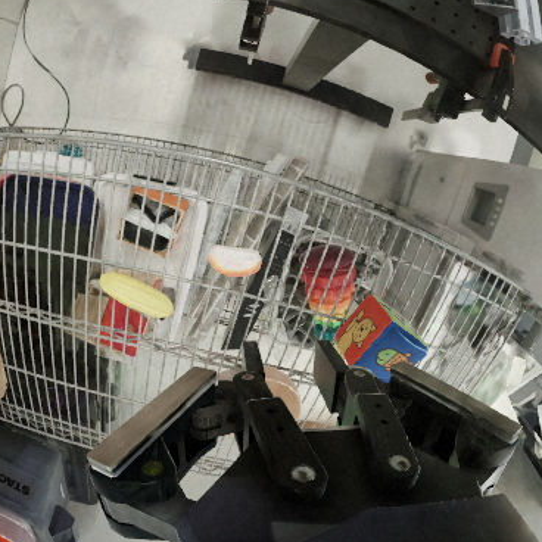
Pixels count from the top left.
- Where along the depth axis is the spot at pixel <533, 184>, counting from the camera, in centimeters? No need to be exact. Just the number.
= 52
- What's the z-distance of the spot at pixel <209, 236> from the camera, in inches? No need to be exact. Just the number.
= 36
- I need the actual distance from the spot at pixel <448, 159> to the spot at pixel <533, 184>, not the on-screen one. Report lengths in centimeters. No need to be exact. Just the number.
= 34
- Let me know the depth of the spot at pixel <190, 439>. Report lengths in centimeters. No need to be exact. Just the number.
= 11
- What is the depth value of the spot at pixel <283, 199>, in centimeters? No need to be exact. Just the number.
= 90
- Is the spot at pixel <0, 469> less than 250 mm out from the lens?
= No
